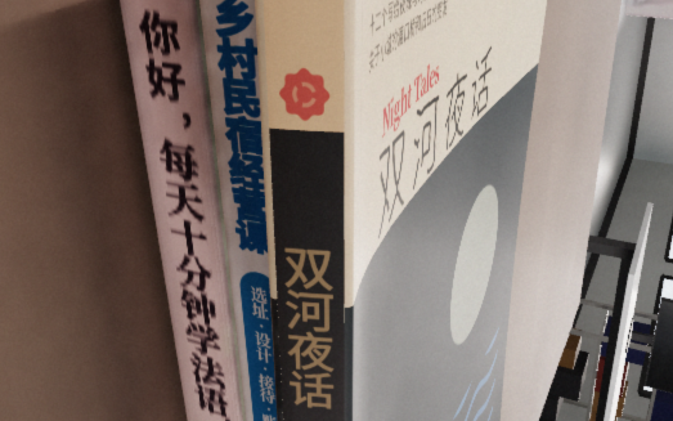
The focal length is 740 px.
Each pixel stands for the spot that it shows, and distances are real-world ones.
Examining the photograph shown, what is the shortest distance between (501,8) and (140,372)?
4.95 inches

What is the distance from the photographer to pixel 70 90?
134 millimetres

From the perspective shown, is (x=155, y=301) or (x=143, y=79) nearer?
(x=143, y=79)

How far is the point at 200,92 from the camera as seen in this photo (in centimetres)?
13.8

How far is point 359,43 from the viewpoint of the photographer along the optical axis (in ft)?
0.329

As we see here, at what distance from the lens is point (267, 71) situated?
0.324 feet

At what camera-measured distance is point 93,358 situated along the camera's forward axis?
0.151 metres

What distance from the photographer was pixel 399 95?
0.129 metres

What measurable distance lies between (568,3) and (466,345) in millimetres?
397

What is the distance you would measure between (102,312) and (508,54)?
0.129 metres

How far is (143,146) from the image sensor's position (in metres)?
0.151

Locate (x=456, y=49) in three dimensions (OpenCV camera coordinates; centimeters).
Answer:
(2.6, -3.5, 16.1)

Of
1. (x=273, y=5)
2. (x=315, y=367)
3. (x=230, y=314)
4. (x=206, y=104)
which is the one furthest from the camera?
(x=230, y=314)

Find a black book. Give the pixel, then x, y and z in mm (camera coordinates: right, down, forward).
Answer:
(389, 117), at (9, -16, 125)

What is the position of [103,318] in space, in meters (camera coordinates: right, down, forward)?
(-0.047, 0.022, 0.152)

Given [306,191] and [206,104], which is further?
[206,104]

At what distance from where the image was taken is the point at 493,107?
20.4cm

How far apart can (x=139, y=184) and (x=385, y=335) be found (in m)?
0.059
